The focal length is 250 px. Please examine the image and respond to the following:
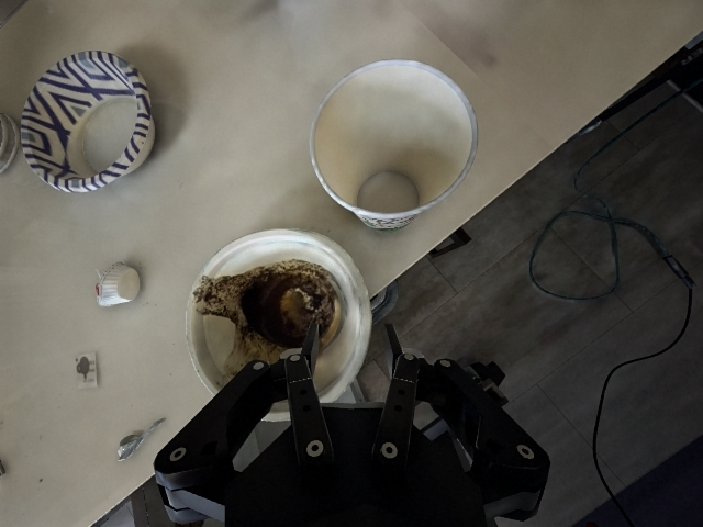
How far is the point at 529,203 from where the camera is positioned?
103.6 cm

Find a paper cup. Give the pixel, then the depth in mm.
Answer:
(404, 145), 195 mm

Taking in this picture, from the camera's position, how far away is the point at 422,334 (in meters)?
1.06

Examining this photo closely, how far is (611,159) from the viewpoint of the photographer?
1.01 meters

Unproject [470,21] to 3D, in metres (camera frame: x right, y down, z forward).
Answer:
(0.119, -0.242, 0.245)

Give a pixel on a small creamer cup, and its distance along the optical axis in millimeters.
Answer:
(126, 282), 261 millimeters

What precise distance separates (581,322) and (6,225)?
1.53 m

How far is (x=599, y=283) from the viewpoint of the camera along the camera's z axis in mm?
981

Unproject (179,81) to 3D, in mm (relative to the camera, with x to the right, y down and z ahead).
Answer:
(-200, -211, 285)

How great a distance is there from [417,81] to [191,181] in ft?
0.83

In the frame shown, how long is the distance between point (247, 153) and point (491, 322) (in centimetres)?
109.2

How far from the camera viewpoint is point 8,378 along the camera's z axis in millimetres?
287

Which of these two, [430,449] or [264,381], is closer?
[430,449]

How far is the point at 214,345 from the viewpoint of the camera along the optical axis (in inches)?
8.32

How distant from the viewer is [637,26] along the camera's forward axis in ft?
0.73

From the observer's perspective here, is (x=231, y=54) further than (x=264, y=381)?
Yes

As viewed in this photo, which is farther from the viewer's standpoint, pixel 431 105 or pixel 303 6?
pixel 303 6

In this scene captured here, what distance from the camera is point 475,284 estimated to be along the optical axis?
1.04 m

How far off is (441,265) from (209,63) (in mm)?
988

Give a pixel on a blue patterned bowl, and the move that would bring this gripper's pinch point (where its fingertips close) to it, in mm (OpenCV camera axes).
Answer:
(79, 149), offset (-323, -188, 105)

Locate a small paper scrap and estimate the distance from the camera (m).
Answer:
(82, 377), 0.272 m
